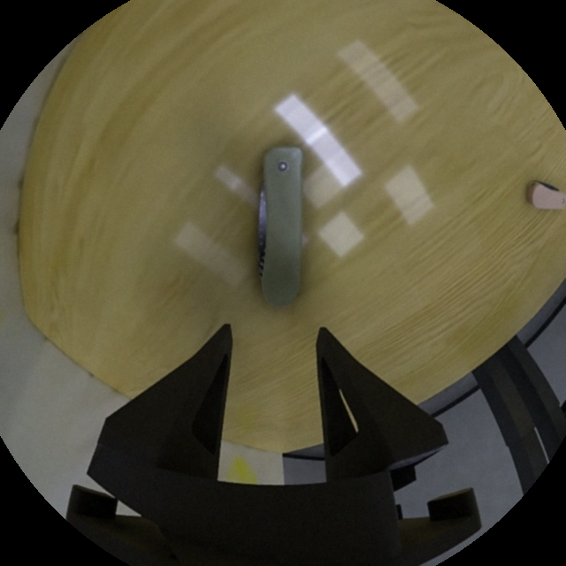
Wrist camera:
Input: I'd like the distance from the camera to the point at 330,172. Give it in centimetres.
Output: 11.0 cm
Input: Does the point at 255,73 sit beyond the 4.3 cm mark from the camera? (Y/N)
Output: Y
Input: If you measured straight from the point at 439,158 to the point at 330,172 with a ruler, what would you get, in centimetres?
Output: 7.5 cm
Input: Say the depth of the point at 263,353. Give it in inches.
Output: 7.6 in
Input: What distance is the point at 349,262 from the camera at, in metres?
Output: 0.142 m
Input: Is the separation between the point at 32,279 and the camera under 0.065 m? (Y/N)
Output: N
